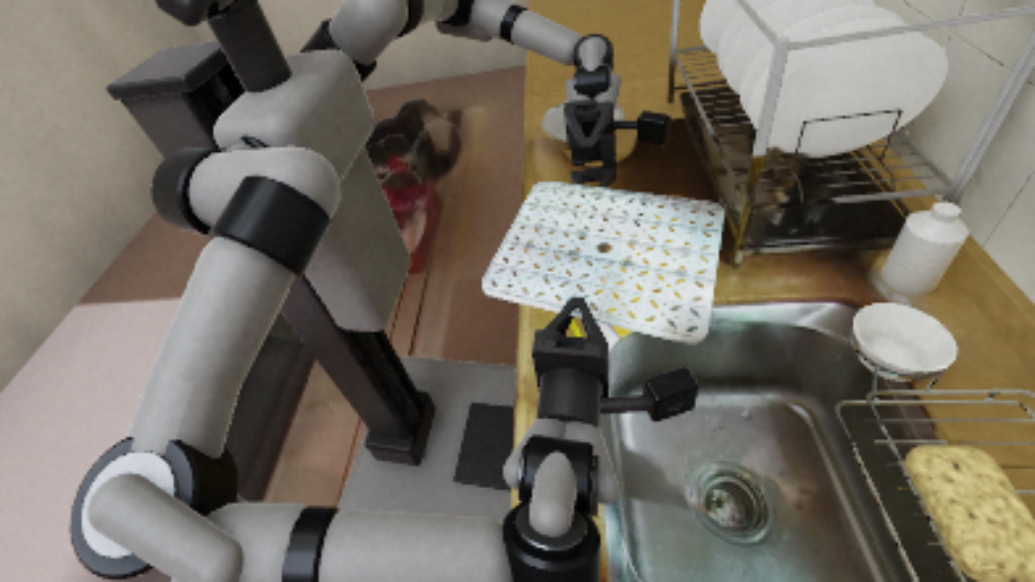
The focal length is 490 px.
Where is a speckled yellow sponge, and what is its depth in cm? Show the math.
Position in the image: (965, 501)
Edge pixels: (945, 541), (1016, 495)
Span in the image = √((1016 − 945)² + (541 − 495)²) = 85 px
True span ≈ 6.3 cm
Distance from the camera = focal length × true span ÷ span in the image = 490 × 6.3 ÷ 85 = 36.3 cm
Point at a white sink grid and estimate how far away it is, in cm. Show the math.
Position in the image: (633, 248)
Edge pixels: (508, 230), (716, 276)
Span in the image = √((716 − 508)² + (276 − 230)²) = 213 px
True span ≈ 24.4 cm
Distance from the camera = focal length × true span ÷ span in the image = 490 × 24.4 ÷ 213 = 56.1 cm
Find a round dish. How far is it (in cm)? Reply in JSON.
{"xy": [878, 325], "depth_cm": 47.1}
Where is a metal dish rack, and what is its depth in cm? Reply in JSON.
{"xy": [1020, 72], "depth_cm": 51.0}
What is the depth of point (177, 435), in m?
0.350
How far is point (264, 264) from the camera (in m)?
0.406
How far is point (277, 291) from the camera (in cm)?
41.7
